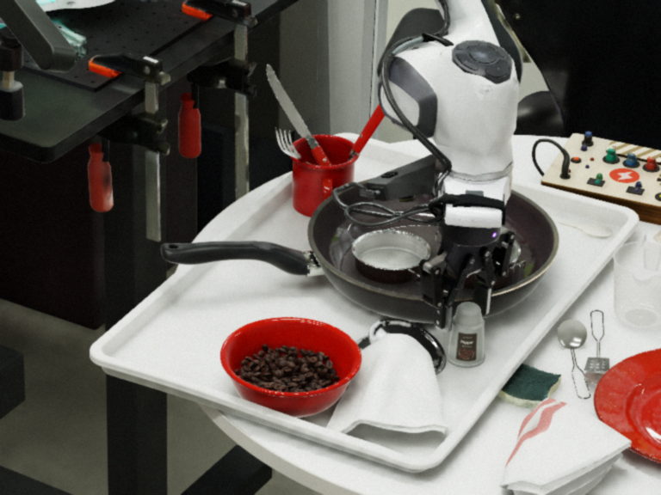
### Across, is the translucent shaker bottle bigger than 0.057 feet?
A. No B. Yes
B

